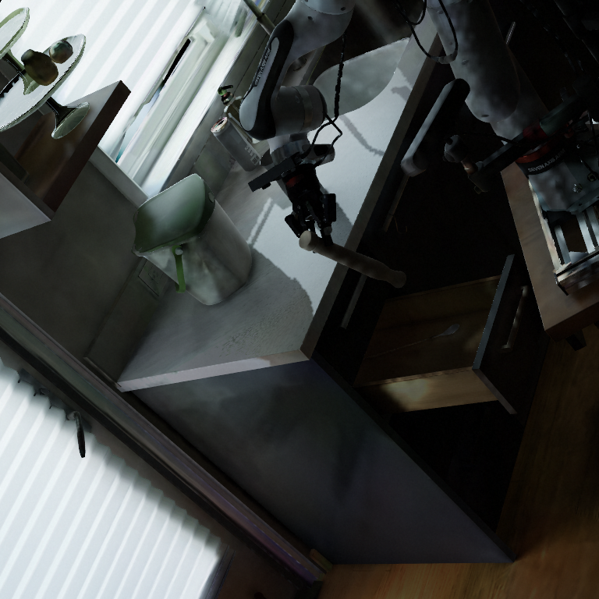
The camera is separated from the beverage can located at (247, 161) by 3.13 meters.
The wooden rod located at (334, 253) and the tiered stand located at (70, 115) are 0.70 meters apart.
In camera coordinates, the bin located at (196, 265) has a depth of 2.68 meters.
Taking the surface at (540, 186) as the reference, the surface at (594, 521) is farther away by 0.46 meters.
The depth at the wooden rod located at (334, 253) is 2.40 meters.
The depth at the surface at (571, 39) is 3.58 meters.
